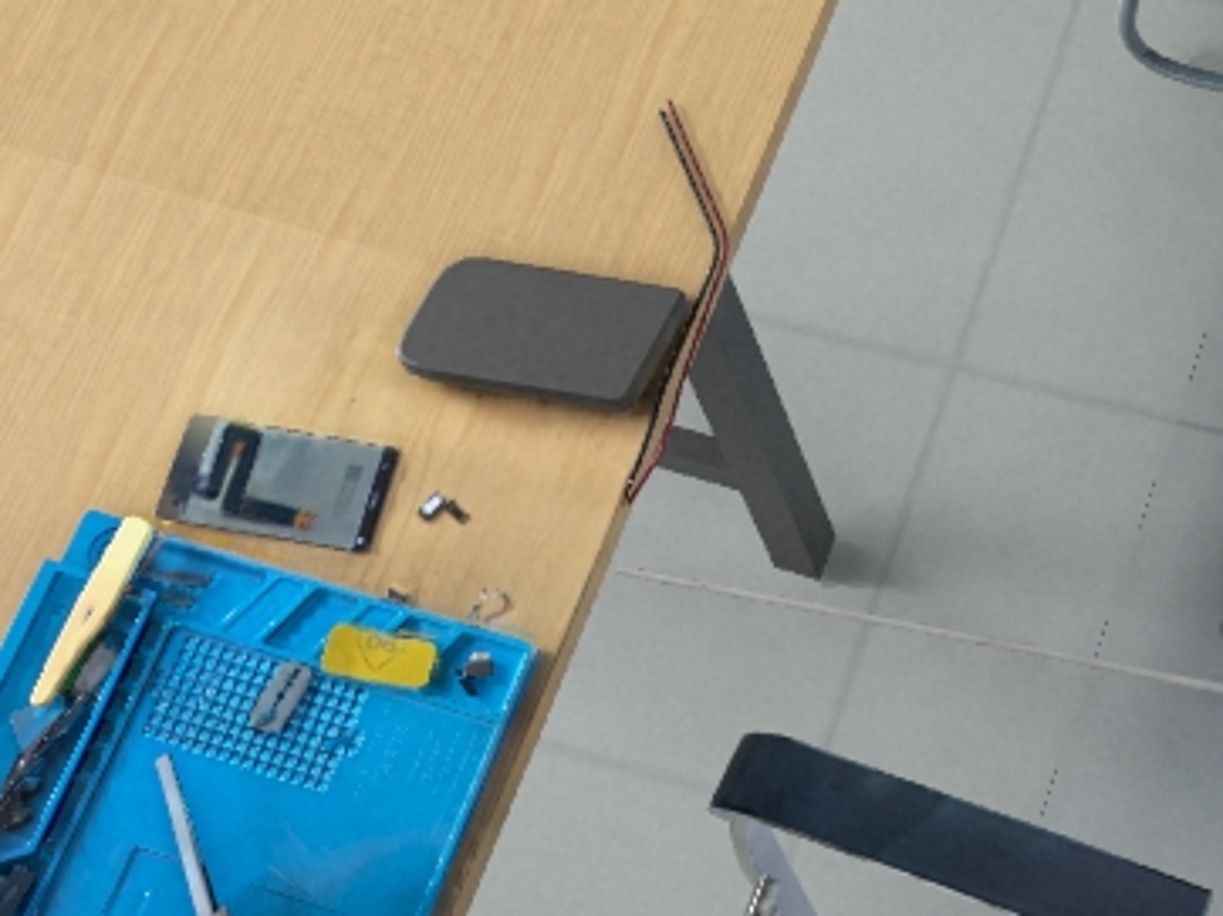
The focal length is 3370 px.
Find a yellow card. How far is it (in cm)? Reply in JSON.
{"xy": [366, 647], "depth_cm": 196.0}
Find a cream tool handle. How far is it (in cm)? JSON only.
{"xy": [96, 610], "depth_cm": 197.5}
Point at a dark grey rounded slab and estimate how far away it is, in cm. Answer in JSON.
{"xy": [555, 332], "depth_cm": 204.5}
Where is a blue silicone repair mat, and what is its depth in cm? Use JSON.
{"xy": [309, 792], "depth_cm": 192.4}
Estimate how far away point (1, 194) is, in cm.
214.3
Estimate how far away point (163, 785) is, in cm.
189.9
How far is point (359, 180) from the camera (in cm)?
212.8
